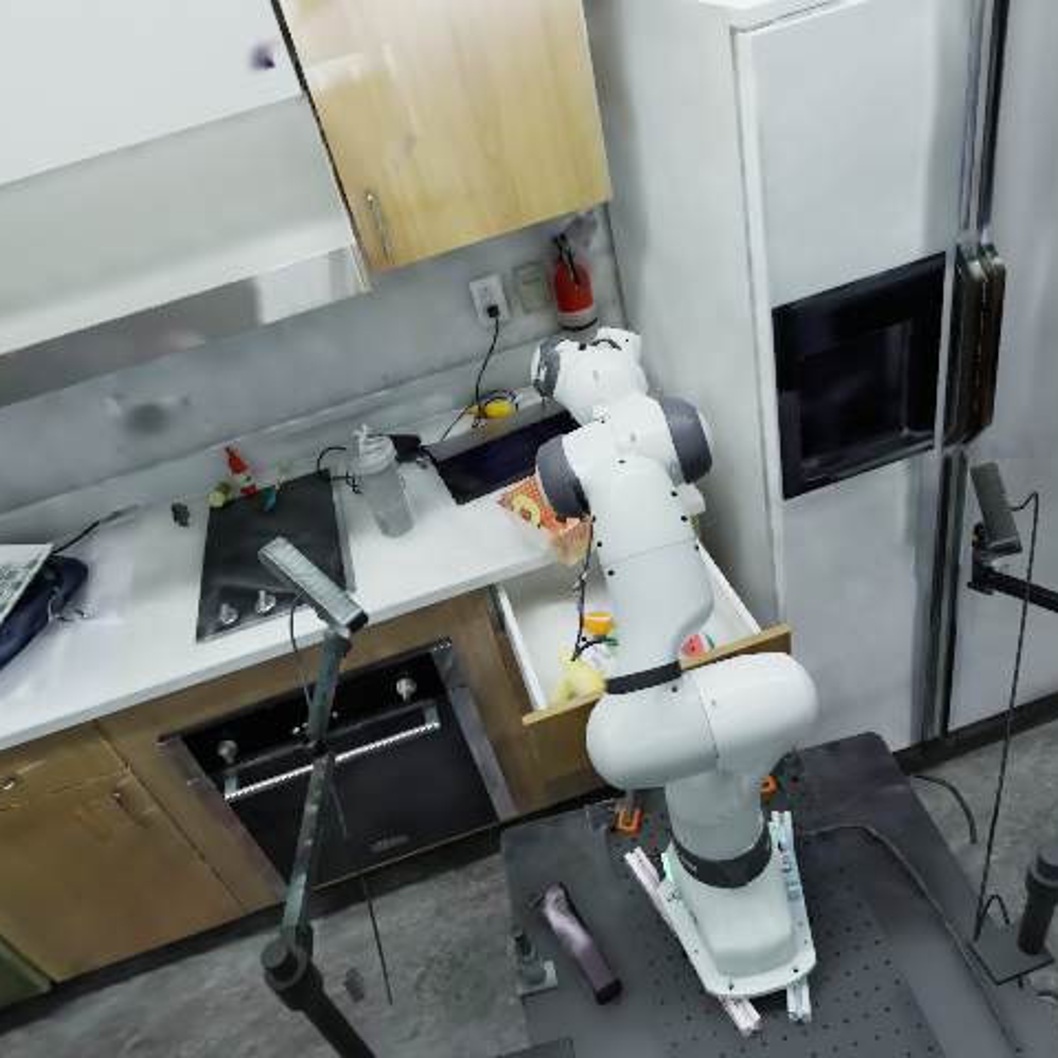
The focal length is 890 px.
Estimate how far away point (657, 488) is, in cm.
96.5
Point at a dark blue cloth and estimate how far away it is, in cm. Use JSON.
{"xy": [58, 571], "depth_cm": 182.8}
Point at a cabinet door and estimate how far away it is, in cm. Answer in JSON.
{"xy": [98, 851], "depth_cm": 184.4}
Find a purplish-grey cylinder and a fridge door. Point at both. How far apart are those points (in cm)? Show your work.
Purplish-grey cylinder: at (583, 955), depth ≈ 116.1 cm
Fridge door: at (878, 120), depth ≈ 118.1 cm
Difference across the image ≈ 117.2 cm
Depth difference = 118.1 - 116.1 = 2.0 cm
Distance = √(difference across the image² + depth difference²) = √(117.2² + 2.0²) = 117.2 cm
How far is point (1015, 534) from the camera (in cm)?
116.6
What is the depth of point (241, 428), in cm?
204.6
